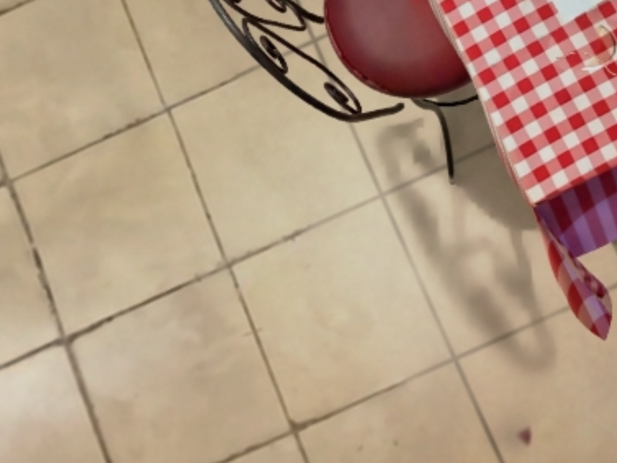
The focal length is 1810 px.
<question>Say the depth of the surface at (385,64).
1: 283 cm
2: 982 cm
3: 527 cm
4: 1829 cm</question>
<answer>1</answer>
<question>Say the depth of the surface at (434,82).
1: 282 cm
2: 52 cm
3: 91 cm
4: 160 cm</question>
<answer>1</answer>
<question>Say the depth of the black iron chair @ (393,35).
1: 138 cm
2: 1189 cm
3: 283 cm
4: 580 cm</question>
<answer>3</answer>
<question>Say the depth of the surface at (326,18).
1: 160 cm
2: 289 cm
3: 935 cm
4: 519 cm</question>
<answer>2</answer>
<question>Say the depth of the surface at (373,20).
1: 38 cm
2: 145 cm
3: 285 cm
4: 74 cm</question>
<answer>3</answer>
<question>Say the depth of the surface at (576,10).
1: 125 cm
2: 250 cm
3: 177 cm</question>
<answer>2</answer>
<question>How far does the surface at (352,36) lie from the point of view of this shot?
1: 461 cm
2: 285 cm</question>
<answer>2</answer>
